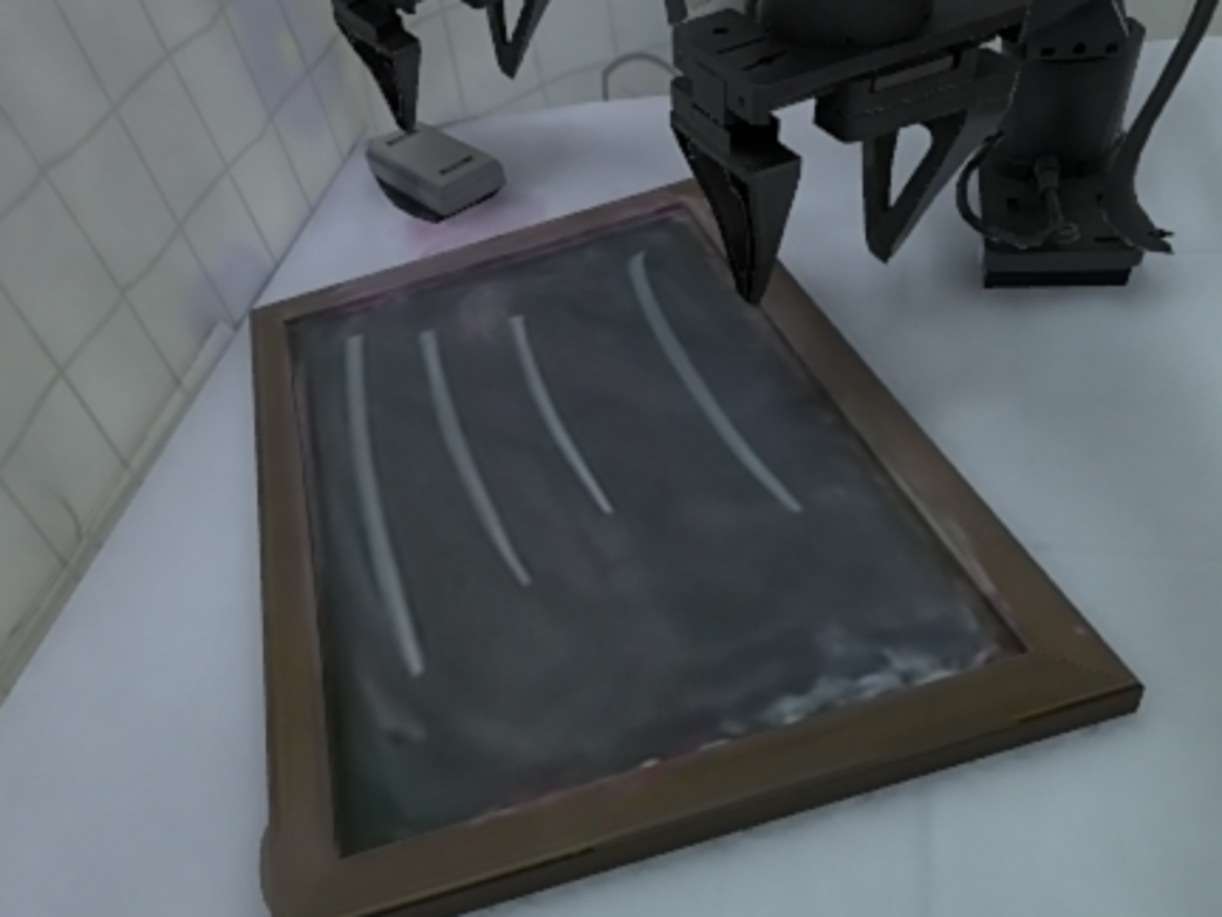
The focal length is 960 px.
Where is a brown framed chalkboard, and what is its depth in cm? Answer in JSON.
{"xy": [796, 607], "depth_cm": 36.2}
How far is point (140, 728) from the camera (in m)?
0.401
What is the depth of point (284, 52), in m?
0.666
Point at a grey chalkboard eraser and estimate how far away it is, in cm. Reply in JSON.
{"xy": [448, 171], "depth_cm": 64.1}
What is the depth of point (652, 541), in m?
0.399
